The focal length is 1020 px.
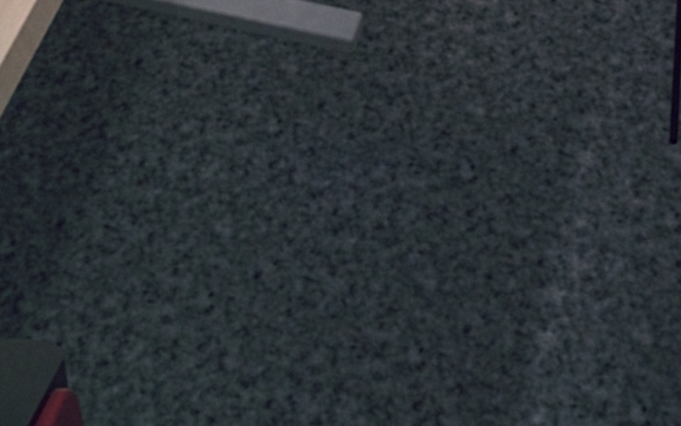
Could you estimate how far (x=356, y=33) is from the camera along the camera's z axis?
4.314 feet

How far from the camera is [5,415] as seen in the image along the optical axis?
146 millimetres

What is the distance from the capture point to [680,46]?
1303 mm

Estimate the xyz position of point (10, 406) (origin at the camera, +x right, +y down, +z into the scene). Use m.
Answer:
(-0.048, 0.028, 0.149)

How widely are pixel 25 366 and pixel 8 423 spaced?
22 mm

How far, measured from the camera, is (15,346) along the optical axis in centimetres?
17.5

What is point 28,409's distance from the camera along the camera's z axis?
148 mm

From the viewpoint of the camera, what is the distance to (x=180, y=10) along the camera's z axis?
135.1 cm

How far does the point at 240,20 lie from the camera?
4.371ft

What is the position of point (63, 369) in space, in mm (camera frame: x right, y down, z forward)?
(-45, 25, 167)

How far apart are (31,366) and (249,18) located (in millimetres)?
1195

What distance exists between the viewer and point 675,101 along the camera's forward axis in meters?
1.26

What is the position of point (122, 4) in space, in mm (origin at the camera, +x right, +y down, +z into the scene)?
(-290, -277, 1375)

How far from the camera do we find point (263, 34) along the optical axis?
4.408ft
